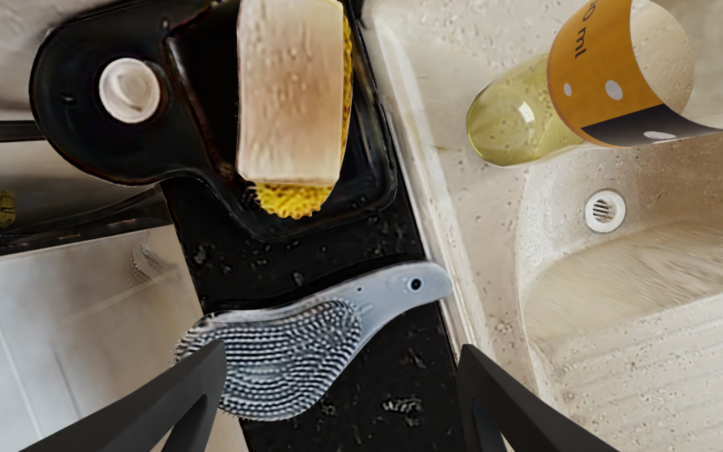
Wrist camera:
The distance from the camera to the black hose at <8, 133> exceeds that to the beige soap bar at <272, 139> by 4 inches.
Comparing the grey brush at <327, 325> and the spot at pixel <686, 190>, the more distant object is the spot at pixel <686, 190>.
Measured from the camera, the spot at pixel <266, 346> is 9 inches away.
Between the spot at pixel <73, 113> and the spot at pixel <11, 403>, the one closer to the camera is the spot at pixel <73, 113>.
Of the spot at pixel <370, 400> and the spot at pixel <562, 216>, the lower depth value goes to the spot at pixel <370, 400>.
